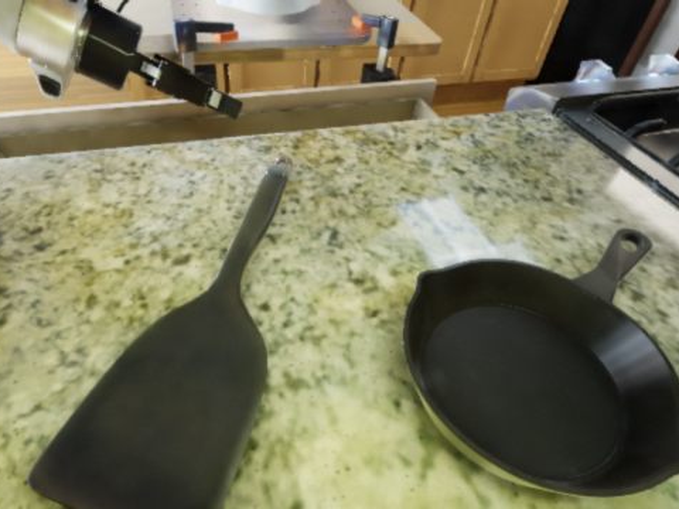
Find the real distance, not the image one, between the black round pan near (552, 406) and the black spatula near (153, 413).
They're about 0.24 meters apart.

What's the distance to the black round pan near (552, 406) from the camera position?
Looks like 0.30 meters.

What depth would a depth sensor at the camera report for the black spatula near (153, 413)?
The black spatula near (153, 413) sits about 0.25 meters away.

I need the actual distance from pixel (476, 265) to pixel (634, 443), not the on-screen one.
Just about 0.14 meters.

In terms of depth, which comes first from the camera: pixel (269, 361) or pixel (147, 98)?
Pixel (269, 361), by the look of it.

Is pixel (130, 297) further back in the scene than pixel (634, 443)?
yep

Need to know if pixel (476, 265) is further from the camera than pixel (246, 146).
nope

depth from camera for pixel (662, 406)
That's 0.28 meters.

